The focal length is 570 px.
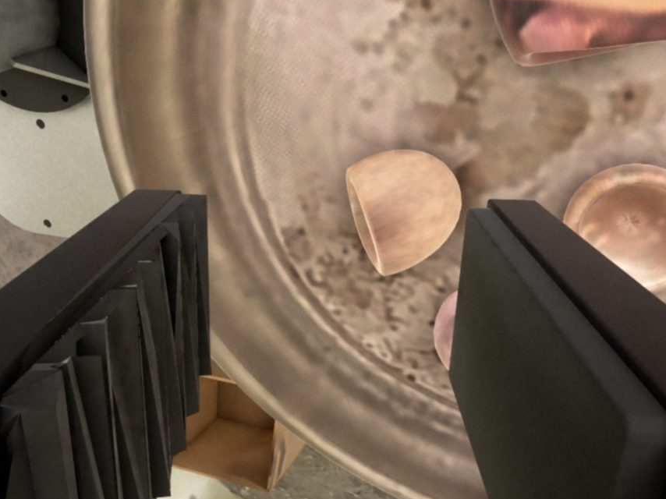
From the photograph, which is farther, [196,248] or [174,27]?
[174,27]

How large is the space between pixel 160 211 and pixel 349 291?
4.95 inches

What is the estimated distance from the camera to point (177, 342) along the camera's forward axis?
6.7 cm

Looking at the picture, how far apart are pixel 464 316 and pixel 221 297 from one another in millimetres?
120

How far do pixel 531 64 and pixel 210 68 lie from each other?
0.087 meters

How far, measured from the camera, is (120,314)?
49mm

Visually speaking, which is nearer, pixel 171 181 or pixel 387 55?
pixel 387 55

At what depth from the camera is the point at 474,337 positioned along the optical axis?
0.072 meters

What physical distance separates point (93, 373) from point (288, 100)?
12.9cm

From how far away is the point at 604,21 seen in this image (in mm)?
94

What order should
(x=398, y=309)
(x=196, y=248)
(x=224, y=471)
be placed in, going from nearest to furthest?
(x=196, y=248)
(x=398, y=309)
(x=224, y=471)

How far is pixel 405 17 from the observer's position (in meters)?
0.140

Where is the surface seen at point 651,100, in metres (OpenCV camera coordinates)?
(0.075, -0.035, 0.135)

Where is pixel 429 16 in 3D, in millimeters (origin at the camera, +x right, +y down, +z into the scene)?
(24, -57, 139)

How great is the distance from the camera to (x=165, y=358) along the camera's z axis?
64 millimetres

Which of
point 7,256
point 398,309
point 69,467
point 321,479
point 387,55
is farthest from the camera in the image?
point 321,479

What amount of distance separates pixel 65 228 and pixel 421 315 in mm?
706

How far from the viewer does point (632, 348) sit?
42mm

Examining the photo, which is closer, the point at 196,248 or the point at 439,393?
the point at 196,248

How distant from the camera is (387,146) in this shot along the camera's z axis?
159mm

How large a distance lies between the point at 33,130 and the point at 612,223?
724mm

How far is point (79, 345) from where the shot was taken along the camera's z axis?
0.044 m

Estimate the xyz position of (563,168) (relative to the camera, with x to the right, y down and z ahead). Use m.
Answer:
(0.060, -0.021, 0.149)
